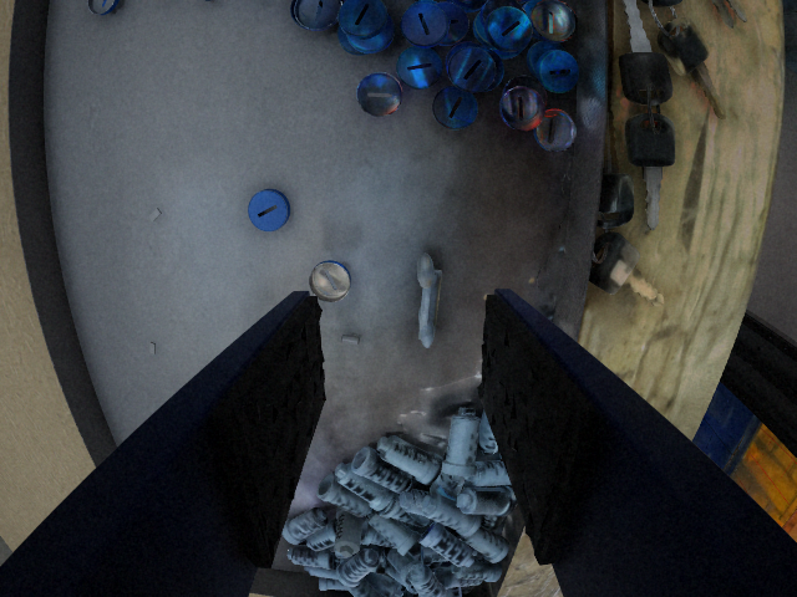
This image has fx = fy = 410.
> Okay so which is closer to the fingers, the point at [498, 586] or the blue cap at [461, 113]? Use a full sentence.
Of the point at [498, 586] and the blue cap at [461, 113], the fingers are closer to the blue cap at [461, 113].
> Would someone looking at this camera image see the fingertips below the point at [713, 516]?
No.
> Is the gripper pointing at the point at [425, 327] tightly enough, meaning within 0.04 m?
Yes
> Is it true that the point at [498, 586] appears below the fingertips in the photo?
Yes.
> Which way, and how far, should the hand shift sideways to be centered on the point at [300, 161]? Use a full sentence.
Compared with the fingertips, the point at [300, 161] sits off to the side by 0.040 m left.
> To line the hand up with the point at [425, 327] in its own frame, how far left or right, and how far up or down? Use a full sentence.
The alignment correction needed for the point at [425, 327] in gripper coordinates is 0.010 m right and 0.021 m down.
